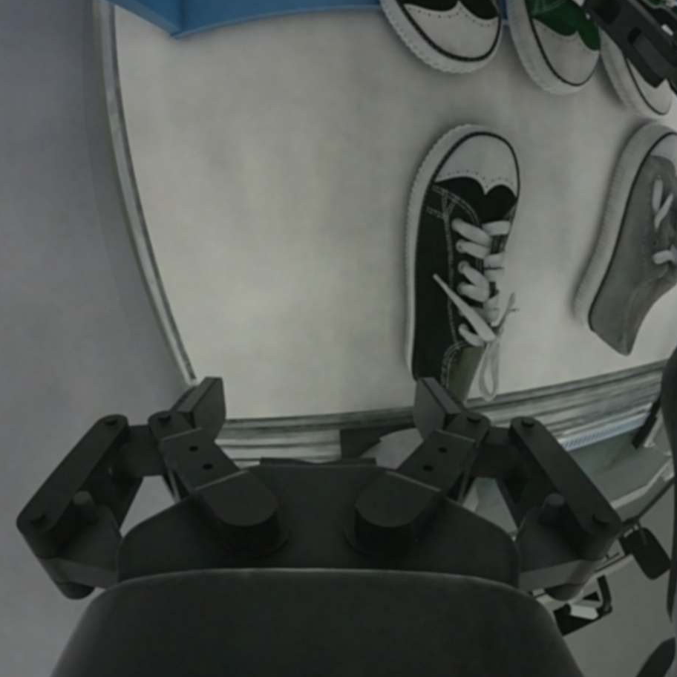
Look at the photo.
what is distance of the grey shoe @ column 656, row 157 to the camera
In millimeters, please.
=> 192 mm.
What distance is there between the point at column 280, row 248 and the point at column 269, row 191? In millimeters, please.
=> I get 51 mm.
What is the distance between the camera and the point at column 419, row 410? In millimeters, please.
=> Around 140 mm.
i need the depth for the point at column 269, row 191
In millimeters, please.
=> The depth is 254 mm.
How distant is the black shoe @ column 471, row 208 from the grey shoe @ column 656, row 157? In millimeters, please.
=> The distance is about 234 mm.
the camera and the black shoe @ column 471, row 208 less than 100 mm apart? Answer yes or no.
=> No.
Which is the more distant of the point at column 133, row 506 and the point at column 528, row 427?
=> The point at column 133, row 506 is farther.
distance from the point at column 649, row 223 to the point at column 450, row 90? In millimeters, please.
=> About 234 mm, straight-line.
